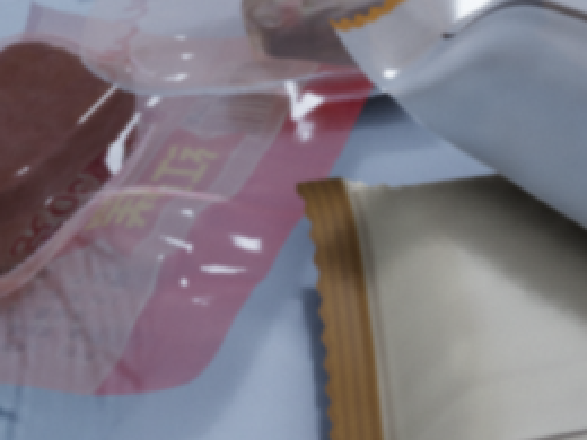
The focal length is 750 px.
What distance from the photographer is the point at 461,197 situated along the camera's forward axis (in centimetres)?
8.8

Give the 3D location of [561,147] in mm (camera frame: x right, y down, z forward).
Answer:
(28, -7, 74)

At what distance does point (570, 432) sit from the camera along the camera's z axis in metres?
0.060

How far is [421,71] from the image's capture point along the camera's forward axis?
0.290 ft

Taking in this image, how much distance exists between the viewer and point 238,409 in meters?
0.088

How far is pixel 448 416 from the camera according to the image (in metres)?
0.068

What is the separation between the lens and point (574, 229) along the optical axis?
0.266 feet

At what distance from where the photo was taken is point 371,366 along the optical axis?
8.2 centimetres

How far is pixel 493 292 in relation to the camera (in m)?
0.076

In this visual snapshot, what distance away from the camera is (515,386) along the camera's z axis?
66 mm

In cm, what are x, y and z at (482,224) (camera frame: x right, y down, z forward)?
(2.2, 0.1, 8.4)
